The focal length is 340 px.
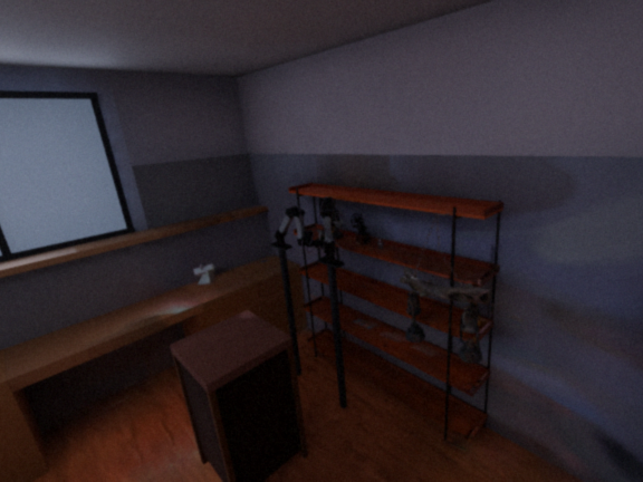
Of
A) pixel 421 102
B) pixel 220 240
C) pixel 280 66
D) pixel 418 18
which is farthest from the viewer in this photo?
pixel 220 240

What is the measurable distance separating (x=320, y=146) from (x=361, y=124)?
530 millimetres

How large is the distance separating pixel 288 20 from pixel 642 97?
5.866ft

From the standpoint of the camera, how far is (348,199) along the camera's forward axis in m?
2.57

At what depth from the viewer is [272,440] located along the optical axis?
2254mm

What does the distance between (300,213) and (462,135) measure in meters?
1.27

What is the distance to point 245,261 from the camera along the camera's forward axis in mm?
4007

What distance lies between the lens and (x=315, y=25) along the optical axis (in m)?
2.03

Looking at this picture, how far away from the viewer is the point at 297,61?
3.00 m

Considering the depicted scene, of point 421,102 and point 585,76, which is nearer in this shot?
point 585,76

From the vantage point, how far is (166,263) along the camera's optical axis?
345.6cm

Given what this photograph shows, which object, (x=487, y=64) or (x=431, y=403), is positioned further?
(x=431, y=403)

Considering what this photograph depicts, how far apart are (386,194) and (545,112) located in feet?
3.82

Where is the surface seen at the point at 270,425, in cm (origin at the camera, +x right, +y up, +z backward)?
(-31.9, -117.9, -221.8)

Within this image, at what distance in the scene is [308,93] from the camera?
3.00m

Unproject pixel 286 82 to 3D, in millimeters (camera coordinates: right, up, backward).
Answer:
(-317, 1470, -3186)

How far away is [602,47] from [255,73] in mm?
2953

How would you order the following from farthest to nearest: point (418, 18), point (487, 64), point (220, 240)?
point (220, 240) > point (418, 18) > point (487, 64)

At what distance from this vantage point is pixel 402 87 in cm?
228.1

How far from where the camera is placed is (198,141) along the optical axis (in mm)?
3663

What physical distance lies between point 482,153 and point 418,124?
500mm

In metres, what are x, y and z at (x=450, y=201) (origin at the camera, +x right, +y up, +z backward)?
(0.853, 0.264, -2.186)

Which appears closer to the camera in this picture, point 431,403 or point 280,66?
point 431,403
